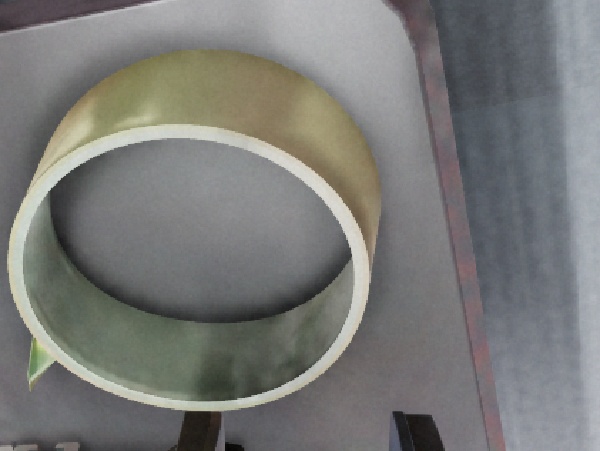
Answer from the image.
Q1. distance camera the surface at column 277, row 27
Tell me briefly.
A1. It's 0.224 meters away.

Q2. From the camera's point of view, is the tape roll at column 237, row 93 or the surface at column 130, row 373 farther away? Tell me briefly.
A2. The surface at column 130, row 373.

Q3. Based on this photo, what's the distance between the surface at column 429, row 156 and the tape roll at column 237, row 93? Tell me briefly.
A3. Around 0.051 meters, point to point.

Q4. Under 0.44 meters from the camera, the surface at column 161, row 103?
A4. Yep

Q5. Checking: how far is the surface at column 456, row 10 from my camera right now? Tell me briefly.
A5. The camera is 1.130 meters from the surface at column 456, row 10.

